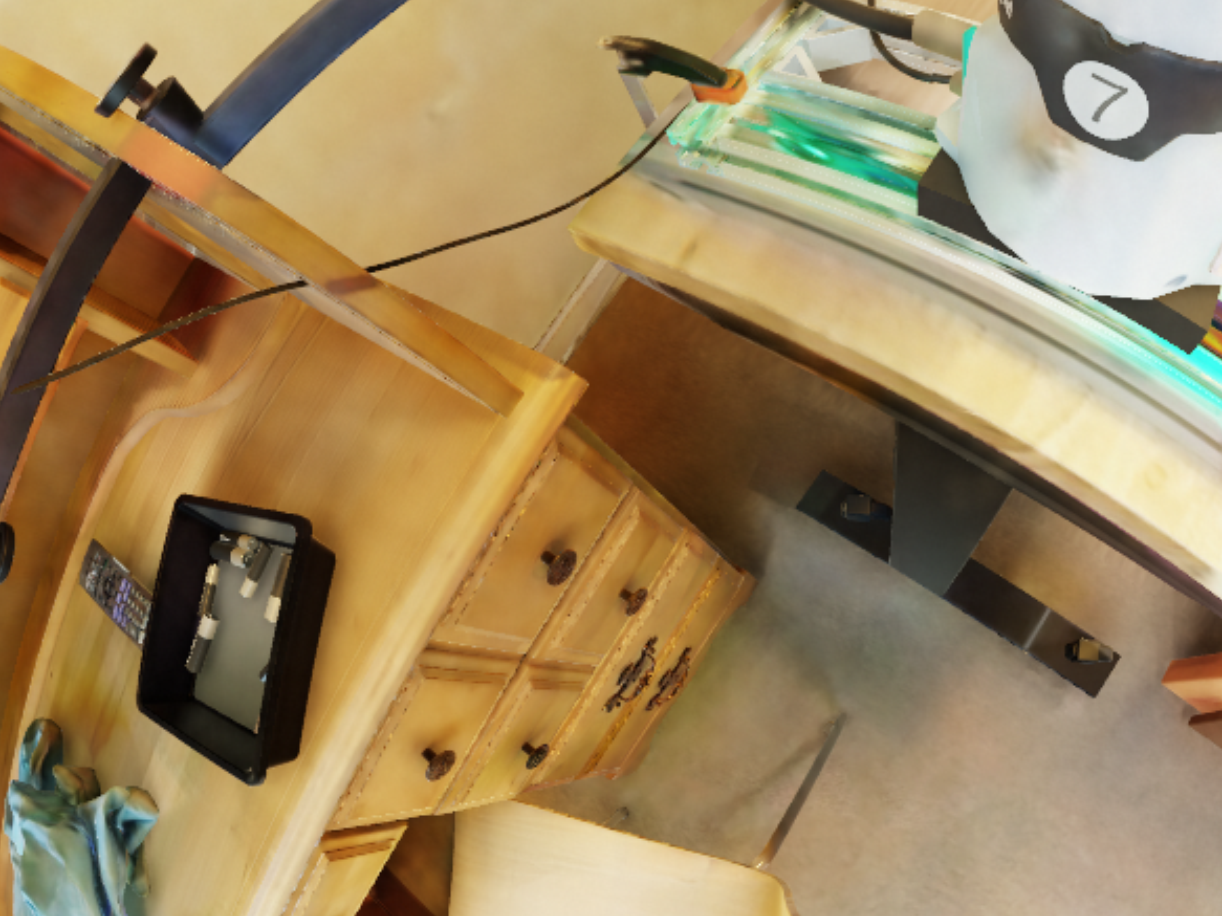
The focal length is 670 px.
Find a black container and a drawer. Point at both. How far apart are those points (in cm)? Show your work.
Black container: at (189, 713), depth ≈ 41.6 cm
Drawer: at (583, 646), depth ≈ 63.6 cm
Offset across the image ≈ 28.8 cm
Depth offset = 63.6 - 41.6 = 22.0 cm
Straight-line distance = sqrt(offset across the image^2 + depth offset^2) = sqrt(28.8^2 + 22.0^2) = 36.2 cm
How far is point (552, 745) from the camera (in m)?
0.724
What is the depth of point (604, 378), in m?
1.304
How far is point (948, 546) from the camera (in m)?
0.674
